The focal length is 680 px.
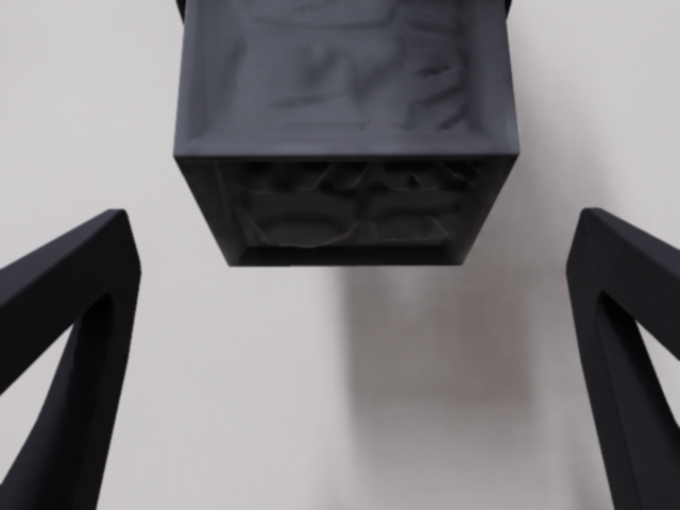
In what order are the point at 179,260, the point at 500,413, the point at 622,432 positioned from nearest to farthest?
1. the point at 622,432
2. the point at 500,413
3. the point at 179,260

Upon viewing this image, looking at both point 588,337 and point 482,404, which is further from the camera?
point 482,404

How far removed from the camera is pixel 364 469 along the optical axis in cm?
24.3

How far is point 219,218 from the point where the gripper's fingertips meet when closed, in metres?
0.028

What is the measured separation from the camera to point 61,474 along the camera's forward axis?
0.313 ft

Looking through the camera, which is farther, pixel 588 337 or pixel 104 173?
pixel 104 173

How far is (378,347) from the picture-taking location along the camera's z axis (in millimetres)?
257

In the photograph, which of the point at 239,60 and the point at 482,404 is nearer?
the point at 239,60

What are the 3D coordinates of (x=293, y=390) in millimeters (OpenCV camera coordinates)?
(-17, 50, 252)

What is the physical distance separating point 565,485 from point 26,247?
22.5cm

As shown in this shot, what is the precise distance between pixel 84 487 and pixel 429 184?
7.2 cm

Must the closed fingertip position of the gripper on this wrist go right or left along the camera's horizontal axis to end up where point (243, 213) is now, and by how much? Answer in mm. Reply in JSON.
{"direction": "left", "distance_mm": 21}

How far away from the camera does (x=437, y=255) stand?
15.1 centimetres

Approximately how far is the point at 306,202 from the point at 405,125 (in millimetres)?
27

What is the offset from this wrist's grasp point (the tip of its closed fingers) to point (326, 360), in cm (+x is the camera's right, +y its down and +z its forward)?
(-0.7, 4.3, 13.9)

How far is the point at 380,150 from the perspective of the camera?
0.104 m

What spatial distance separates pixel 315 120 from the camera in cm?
10.6

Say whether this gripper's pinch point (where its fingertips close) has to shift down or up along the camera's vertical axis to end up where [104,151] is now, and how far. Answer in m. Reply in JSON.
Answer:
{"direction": "up", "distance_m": 0.041}

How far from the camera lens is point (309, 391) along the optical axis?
25.2 centimetres

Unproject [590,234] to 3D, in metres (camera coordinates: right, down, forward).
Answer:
(0.040, -0.003, 0.108)

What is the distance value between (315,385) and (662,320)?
180 mm

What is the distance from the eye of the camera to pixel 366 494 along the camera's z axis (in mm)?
240

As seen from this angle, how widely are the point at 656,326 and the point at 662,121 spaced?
0.761 feet

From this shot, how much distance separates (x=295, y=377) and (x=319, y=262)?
111 mm

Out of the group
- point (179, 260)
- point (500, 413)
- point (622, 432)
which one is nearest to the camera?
point (622, 432)

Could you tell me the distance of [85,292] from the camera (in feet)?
0.314

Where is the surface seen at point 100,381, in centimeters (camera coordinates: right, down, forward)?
(-3.6, 1.9, 10.2)
